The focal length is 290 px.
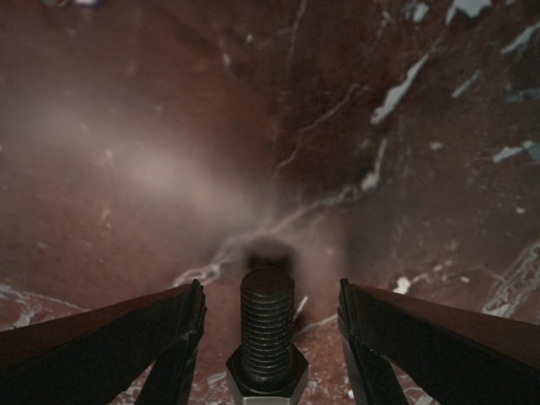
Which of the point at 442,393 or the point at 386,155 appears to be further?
the point at 386,155

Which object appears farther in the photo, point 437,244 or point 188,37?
point 437,244

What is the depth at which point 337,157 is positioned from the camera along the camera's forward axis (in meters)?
0.077

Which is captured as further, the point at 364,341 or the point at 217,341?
the point at 217,341

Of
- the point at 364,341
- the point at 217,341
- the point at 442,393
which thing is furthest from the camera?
the point at 217,341

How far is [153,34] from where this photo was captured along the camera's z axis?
6.6cm

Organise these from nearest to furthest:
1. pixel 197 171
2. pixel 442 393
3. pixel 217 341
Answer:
pixel 442 393 → pixel 197 171 → pixel 217 341

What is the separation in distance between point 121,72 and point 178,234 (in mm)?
45

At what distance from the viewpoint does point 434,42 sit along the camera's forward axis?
0.217 ft

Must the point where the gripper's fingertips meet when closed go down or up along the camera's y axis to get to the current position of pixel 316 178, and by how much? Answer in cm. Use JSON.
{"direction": "up", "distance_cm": 3.6}

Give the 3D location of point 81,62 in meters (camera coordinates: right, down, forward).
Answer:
(-0.044, -0.033, 0.068)

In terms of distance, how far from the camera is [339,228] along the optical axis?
0.086 metres

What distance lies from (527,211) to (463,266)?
0.024 meters

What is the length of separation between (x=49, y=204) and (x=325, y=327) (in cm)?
9.6

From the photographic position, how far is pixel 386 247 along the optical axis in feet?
0.293

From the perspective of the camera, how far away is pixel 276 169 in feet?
0.258

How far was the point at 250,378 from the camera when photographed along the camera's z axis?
3.40 inches

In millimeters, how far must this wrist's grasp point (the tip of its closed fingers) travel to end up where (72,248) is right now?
64

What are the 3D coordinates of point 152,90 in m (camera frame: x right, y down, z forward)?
(-0.029, -0.027, 0.071)

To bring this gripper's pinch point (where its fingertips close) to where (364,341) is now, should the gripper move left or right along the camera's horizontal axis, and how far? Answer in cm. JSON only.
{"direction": "right", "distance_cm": 1.9}

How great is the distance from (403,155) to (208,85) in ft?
0.175

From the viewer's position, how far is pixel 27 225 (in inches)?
3.39

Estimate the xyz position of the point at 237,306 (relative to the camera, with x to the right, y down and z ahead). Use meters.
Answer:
(-0.011, 0.035, 0.099)

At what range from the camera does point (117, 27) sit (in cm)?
6.5

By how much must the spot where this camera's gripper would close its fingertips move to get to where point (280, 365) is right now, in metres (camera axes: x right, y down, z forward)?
(0.003, 0.019, 0.003)

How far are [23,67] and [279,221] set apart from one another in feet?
0.242

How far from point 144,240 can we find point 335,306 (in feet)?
0.217
